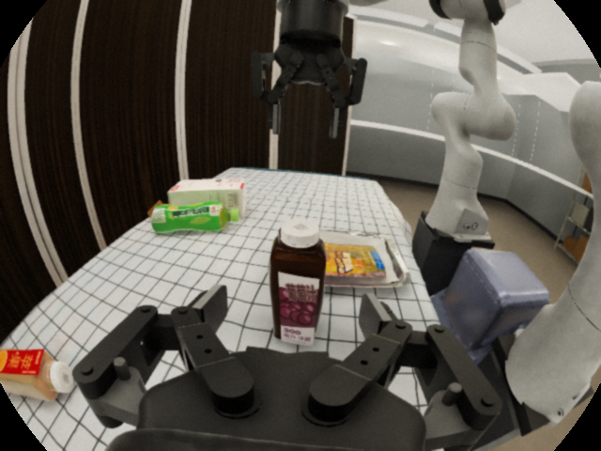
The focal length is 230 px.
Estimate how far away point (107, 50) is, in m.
0.554
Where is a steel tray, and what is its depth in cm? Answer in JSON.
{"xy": [403, 274], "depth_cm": 39.0}
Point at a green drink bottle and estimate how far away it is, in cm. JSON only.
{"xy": [182, 219], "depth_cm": 49.3}
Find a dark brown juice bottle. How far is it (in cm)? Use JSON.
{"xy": [298, 314], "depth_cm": 25.1}
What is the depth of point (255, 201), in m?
0.712
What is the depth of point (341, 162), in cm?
154.2
